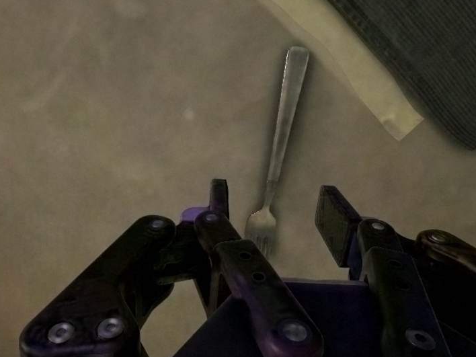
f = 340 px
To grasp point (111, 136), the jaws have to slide left.
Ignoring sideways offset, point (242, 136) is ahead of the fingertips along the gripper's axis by one hundred five millimetres.
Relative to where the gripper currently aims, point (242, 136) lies six millimetres to the left and three millimetres up.
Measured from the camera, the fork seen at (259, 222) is two hundred ninety millimetres away.
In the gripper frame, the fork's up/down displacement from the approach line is seventy-two millimetres down.
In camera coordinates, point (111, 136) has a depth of two hundred sixty-eight millimetres.
